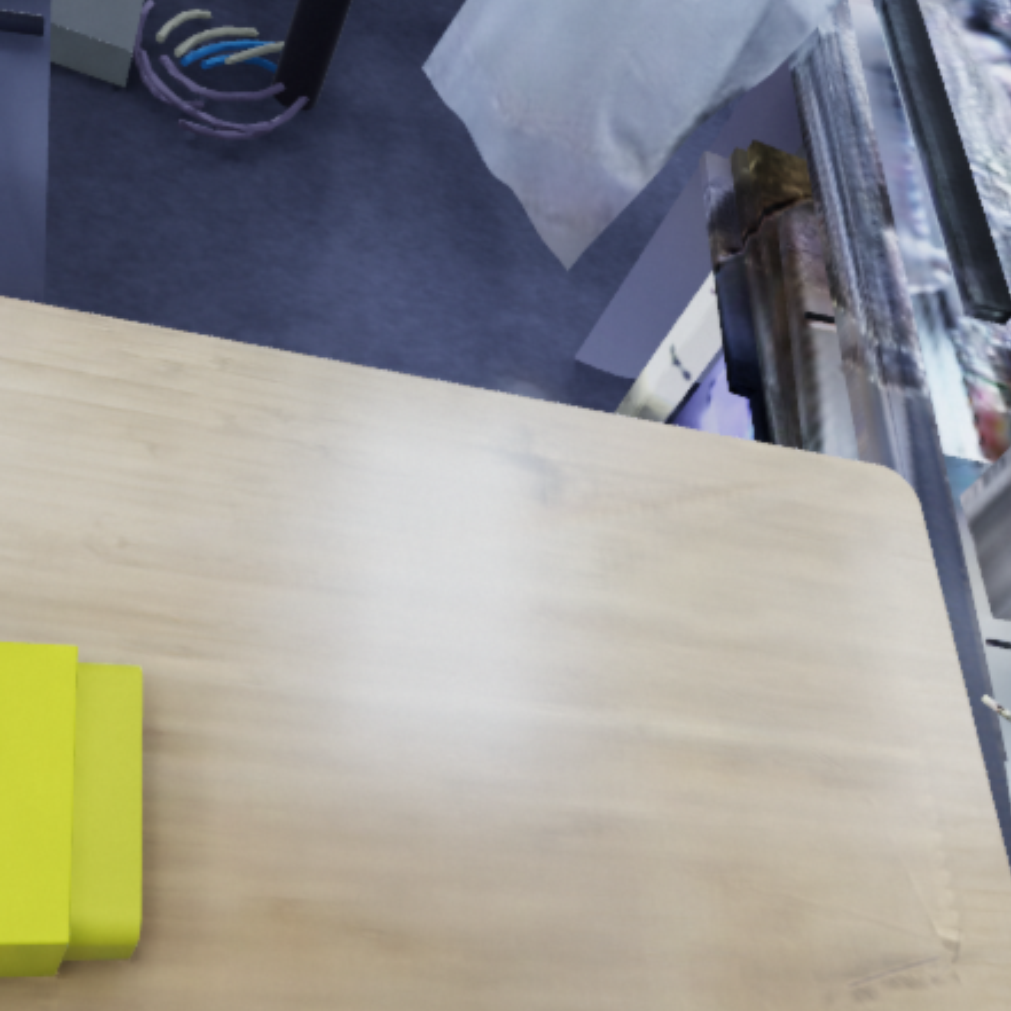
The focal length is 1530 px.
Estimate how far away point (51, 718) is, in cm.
46.8
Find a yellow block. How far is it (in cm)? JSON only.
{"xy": [37, 769], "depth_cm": 45.7}
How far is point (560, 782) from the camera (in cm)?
56.0
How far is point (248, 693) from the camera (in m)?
0.533
